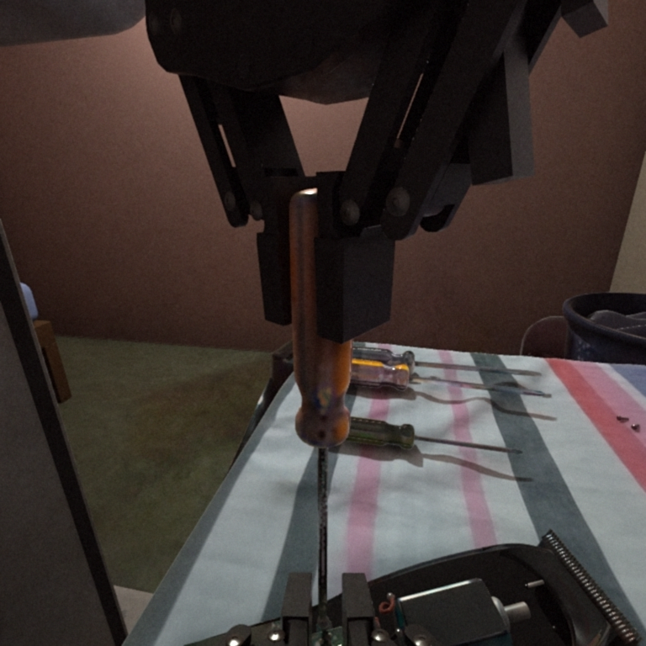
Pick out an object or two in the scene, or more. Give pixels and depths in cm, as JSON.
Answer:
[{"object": "orange screwdriver", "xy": [330, 427], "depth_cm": 9.3}, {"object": "flat head screwdriver", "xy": [399, 360], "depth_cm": 32.6}]

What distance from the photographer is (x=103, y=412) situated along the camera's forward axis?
1493 mm

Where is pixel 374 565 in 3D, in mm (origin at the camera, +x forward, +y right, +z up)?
(168, 23, -110)

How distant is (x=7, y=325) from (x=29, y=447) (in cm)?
10.6

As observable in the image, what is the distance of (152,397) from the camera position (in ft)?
5.233

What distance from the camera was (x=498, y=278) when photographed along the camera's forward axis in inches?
64.83

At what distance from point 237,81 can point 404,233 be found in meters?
0.044

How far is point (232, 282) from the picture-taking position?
6.309 ft

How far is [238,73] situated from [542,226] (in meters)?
1.772

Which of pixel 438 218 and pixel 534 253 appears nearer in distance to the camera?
pixel 438 218

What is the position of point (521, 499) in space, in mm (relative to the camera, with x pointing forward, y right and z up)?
(203, 109, -96)

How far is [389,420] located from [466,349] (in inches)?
64.94

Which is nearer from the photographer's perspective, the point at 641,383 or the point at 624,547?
the point at 624,547

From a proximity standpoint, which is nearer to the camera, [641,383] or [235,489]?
[235,489]

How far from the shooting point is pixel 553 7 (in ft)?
0.165

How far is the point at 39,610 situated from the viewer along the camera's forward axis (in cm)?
33.1

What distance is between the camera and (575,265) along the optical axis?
1.564m

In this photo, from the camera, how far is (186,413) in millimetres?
1478
